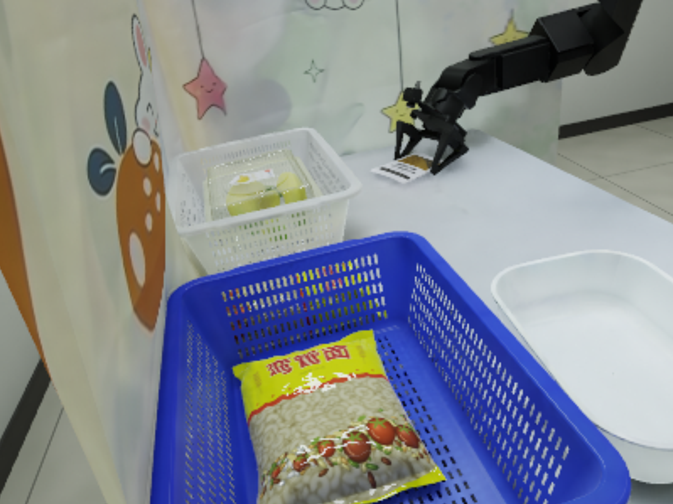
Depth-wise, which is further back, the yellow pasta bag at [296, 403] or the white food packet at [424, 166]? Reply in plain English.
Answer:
Looking at the yellow pasta bag at [296, 403] and the white food packet at [424, 166], the one further back is the white food packet.
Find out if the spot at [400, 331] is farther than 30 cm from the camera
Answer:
yep
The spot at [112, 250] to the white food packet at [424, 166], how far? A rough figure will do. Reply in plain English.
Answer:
As the crow flies, the spot at [112, 250] to the white food packet at [424, 166] is 75 cm.
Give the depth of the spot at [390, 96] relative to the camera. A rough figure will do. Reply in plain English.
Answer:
The camera's distance to the spot at [390, 96] comes out to 107 cm.
